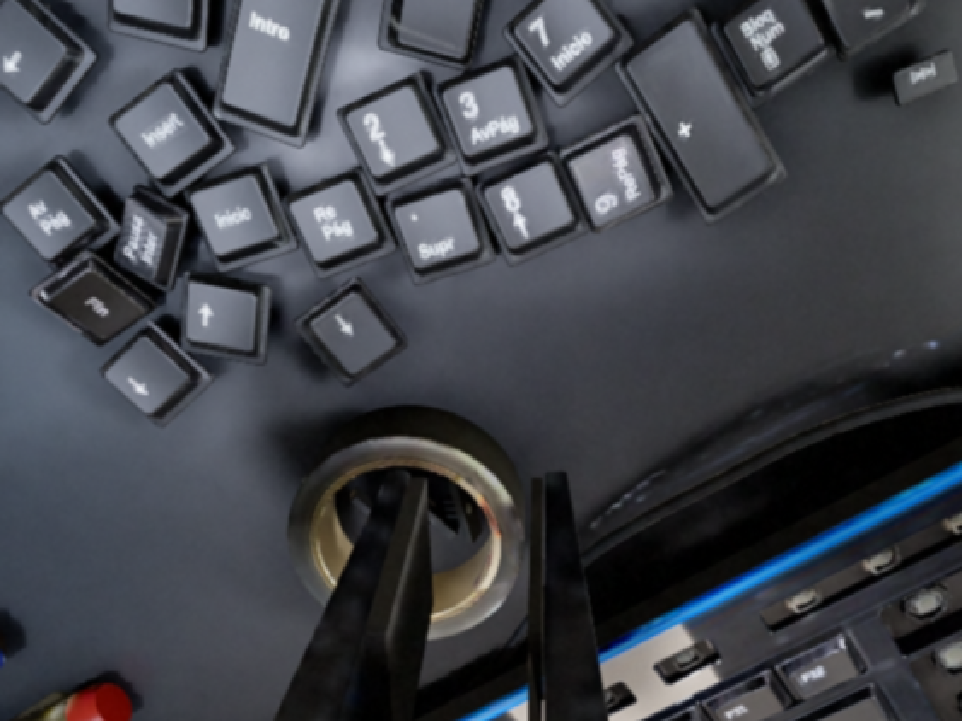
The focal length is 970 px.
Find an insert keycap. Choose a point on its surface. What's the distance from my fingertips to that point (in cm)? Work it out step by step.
Where the fingertips would meet: pixel (479, 541), depth ≈ 18.8 cm
Insert keycap: pixel (158, 128), depth ≈ 18.4 cm
Forward = object depth − fingertip depth = 18.4 − 18.8 = -0.4 cm
Right of the fingertips ≈ -6.0 cm
Down from the fingertips ≈ -7.8 cm
Total distance = √(forward² + right² + down²) = √((-0.4)² + (-6.0)² + (-7.8)²) = 9.8 cm
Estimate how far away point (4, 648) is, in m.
0.240
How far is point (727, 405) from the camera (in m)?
0.219
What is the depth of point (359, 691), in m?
0.132
